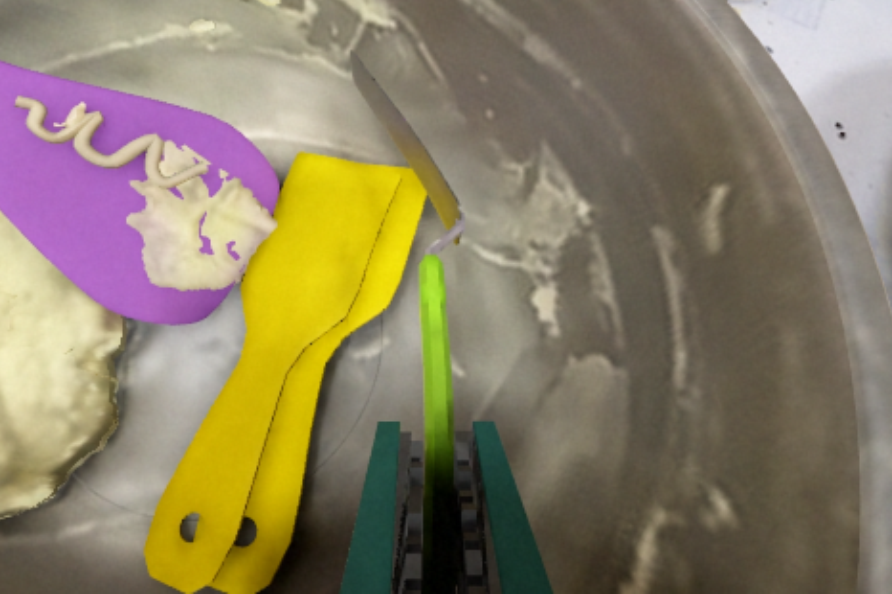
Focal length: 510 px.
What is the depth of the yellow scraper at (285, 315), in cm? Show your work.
Actual span ≈ 17.5 cm
Opposite edges: (166, 584), (354, 163)
Apparent span = √((354 − 166)² + (584 − 163)²) = 461 px
Distance from the camera = focal length × actual span / apparent span = 510 × 17.5 / 461 = 19.4 cm
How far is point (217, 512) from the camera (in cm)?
18.1
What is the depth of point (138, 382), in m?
0.21
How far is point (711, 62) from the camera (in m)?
0.14
